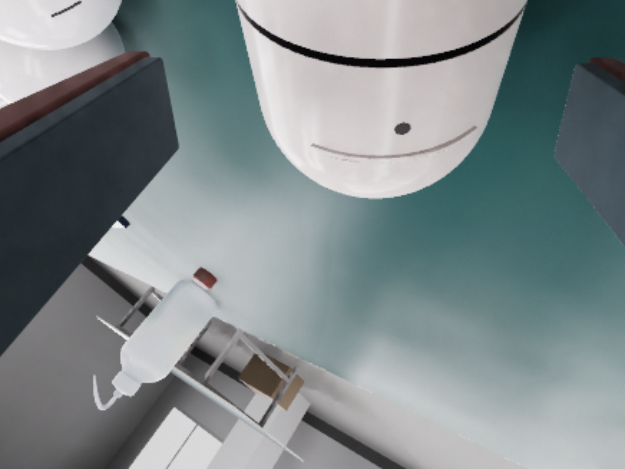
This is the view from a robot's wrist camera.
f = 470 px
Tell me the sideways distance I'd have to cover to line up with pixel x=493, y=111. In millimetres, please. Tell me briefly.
Best guess: 44 millimeters right.
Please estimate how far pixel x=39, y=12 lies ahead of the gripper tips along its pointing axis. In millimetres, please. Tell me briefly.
Approximately 69 millimeters.
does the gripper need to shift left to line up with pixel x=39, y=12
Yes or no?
Yes
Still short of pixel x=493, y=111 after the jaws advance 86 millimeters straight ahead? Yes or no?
No
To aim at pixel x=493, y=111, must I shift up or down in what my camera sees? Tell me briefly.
Down, in the image.
